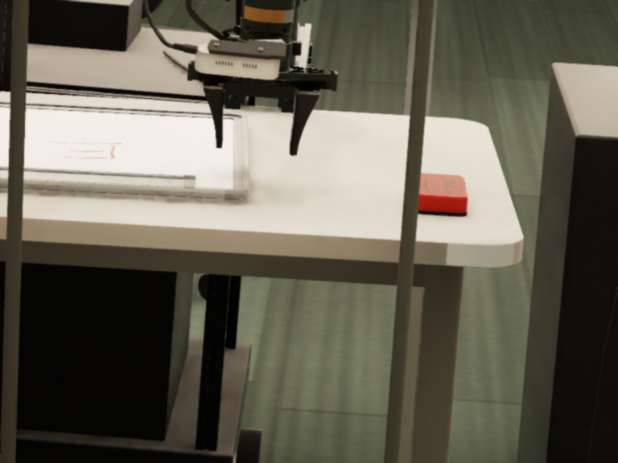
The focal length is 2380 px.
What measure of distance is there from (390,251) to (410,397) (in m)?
0.63

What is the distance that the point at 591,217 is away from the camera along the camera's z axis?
3.35 metres

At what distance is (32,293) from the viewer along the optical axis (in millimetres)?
3338

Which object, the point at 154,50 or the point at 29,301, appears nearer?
the point at 29,301

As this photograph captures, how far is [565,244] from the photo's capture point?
11.082 feet

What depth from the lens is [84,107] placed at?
2922 millimetres

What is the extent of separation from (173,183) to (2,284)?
825mm

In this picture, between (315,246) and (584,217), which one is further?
(584,217)

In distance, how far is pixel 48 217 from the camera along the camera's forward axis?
2459 millimetres

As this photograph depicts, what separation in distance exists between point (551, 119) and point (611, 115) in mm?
310

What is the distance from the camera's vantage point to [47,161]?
2.65 metres

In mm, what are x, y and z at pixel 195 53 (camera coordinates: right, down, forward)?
(-121, -189, 2523)

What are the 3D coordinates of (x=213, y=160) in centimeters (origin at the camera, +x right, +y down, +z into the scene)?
(-10.8, -8.1, 270.5)

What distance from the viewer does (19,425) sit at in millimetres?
3377

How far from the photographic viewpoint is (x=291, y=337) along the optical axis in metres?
4.61

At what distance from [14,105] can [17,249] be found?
149 mm

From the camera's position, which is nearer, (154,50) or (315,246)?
(315,246)

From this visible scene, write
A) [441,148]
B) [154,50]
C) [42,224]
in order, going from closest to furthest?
[42,224] → [441,148] → [154,50]

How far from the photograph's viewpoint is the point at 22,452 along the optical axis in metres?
3.34

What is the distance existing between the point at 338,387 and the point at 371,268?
1822mm

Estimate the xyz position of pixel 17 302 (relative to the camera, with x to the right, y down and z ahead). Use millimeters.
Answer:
(-298, 73, 2430)

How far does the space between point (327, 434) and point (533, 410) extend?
47.9 cm

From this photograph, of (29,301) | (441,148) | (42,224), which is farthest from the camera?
(29,301)
